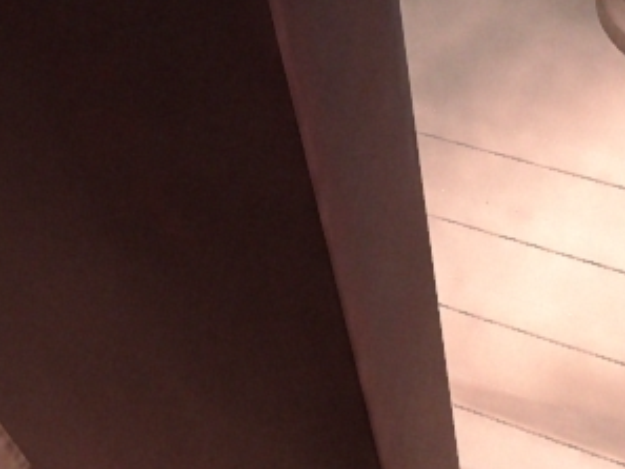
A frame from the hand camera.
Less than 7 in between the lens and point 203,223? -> yep
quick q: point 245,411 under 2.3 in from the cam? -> nope
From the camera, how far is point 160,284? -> Close to 3.2 in.
